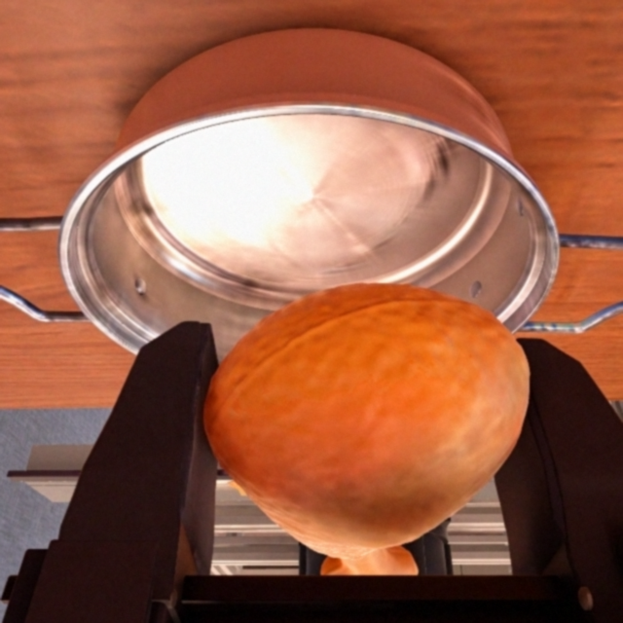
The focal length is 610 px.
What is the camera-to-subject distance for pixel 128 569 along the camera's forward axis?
0.075 metres

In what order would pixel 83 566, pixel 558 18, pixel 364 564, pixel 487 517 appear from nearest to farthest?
pixel 83 566 < pixel 558 18 < pixel 364 564 < pixel 487 517

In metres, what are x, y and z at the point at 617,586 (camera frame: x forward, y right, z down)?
(0.076, 0.038, 0.034)

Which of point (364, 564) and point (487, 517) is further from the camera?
point (487, 517)

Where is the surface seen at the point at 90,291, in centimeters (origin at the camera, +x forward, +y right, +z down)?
(13.2, -4.8, -0.4)

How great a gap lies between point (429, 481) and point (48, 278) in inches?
5.35

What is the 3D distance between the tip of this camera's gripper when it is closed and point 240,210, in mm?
58

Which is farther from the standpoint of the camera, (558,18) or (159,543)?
(558,18)

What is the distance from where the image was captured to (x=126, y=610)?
7.1 centimetres

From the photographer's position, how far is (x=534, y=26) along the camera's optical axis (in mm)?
110

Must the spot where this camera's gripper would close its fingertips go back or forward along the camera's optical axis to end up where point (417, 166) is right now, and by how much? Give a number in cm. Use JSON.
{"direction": "forward", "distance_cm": 2.4}

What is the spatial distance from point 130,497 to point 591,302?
0.510 feet

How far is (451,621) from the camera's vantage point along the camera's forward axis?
0.081 m

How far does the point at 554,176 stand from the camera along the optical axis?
0.142 m

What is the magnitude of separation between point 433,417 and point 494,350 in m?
0.014

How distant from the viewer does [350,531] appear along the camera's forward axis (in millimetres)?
90

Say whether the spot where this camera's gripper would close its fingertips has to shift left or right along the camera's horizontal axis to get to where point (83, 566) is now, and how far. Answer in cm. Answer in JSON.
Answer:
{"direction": "left", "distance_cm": 3.7}

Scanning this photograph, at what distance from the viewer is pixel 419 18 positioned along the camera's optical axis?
108 millimetres

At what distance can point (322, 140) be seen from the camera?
13.0cm

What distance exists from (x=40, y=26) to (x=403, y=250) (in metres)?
0.097

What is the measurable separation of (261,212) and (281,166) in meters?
0.016

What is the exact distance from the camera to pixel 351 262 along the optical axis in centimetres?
16.7

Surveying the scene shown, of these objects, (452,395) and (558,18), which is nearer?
(452,395)

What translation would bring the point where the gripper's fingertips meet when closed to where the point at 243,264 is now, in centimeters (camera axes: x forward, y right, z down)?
(5.6, -2.7, -2.5)

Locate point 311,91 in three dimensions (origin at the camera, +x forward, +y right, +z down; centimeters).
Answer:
(9.5, 0.0, -3.4)

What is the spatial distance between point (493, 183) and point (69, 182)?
0.099 meters

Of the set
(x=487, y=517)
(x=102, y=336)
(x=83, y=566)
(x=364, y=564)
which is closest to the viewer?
(x=83, y=566)
